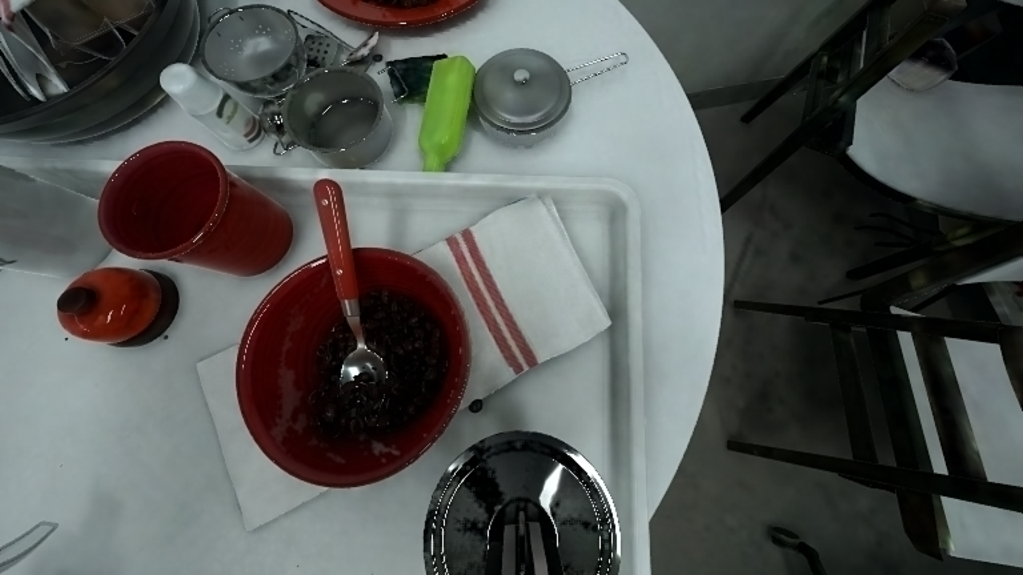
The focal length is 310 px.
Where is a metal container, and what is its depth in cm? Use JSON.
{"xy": [269, 44], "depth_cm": 33.6}
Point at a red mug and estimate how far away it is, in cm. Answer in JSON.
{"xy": [160, 205], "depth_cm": 25.1}
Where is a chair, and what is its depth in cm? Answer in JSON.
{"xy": [950, 128], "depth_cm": 72.1}
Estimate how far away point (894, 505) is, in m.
0.892
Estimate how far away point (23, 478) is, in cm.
25.4
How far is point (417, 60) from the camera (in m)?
0.327
